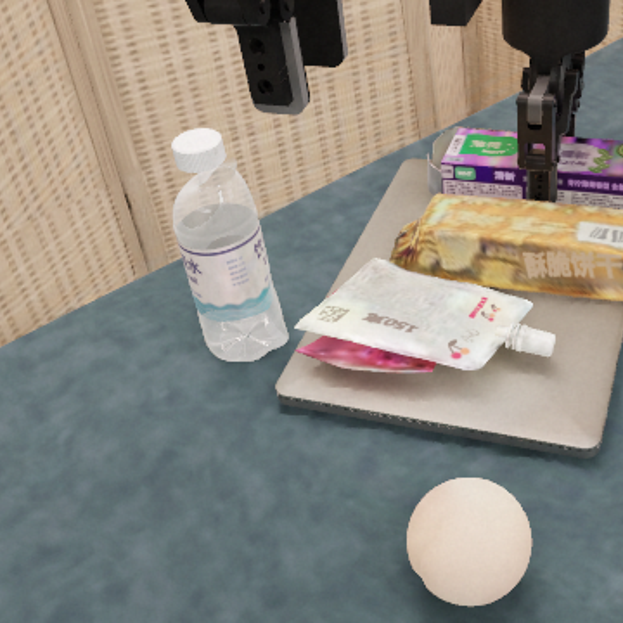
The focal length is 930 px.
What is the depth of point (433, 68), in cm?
154.9
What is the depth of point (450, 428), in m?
0.567
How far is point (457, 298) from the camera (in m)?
0.609
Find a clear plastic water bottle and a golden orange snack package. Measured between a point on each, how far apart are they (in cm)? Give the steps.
Clear plastic water bottle: at (213, 272), depth ≈ 59.4 cm
Golden orange snack package: at (577, 251), depth ≈ 62.8 cm
Gap in the image plane ≈ 23.9 cm
Depth gap = 62.8 − 59.4 = 3.4 cm
Total distance = √(gap in the image plane² + depth gap²) = √(23.9² + 3.4²) = 24.1 cm
